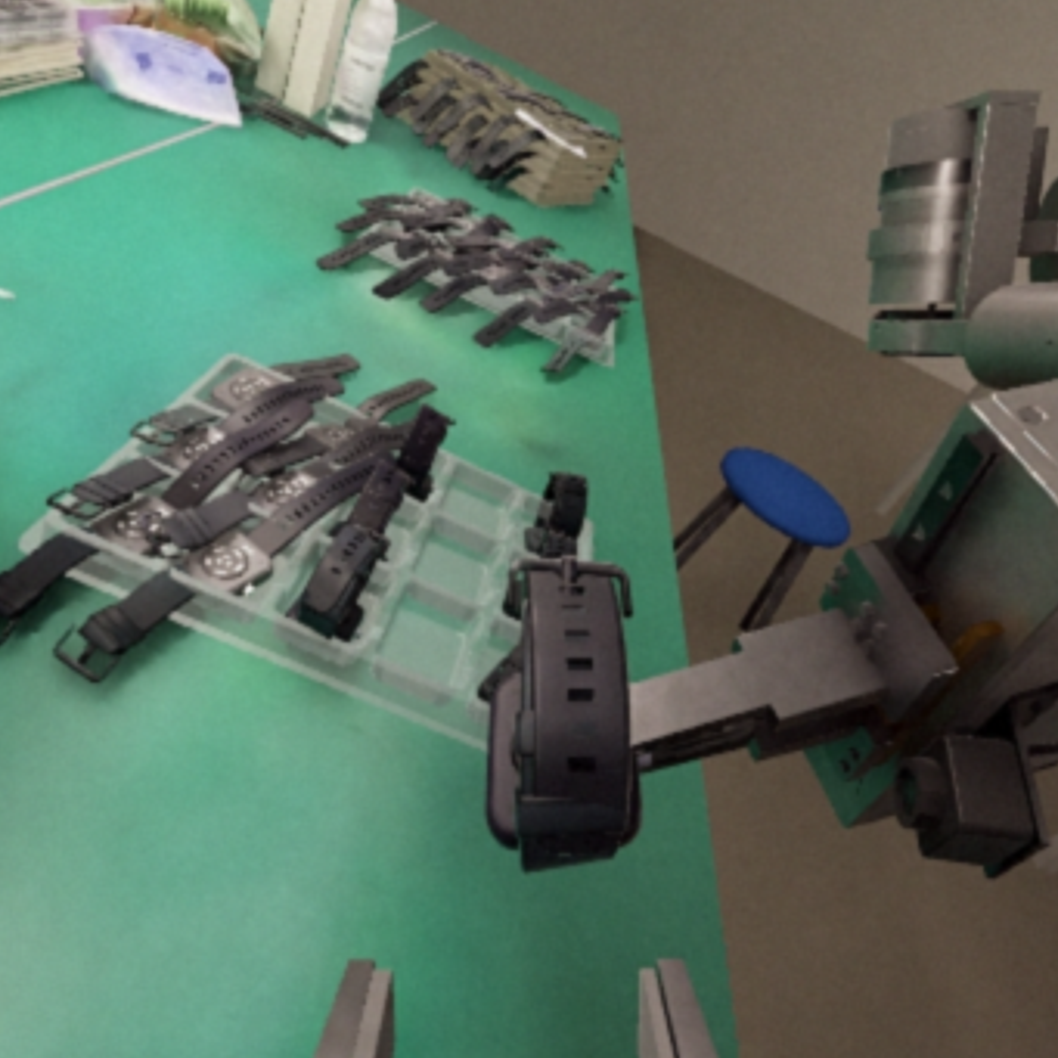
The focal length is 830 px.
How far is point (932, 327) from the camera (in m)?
0.51
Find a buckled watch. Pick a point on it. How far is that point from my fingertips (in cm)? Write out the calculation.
Where the fingertips would meet: at (515, 1003), depth ≈ 13.2 cm
Buckled watch: at (535, 736), depth ≈ 16.1 cm
Forward = object depth - fingertip depth = 16.1 - 13.2 = 2.9 cm
Right of the fingertips ≈ 0.4 cm
Down from the fingertips ≈ -3.6 cm
Distance = sqrt(forward^2 + right^2 + down^2) = sqrt(2.9^2 + 0.4^2 + (-3.6)^2) = 4.6 cm
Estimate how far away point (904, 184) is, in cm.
50.9
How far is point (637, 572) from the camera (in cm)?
63.9
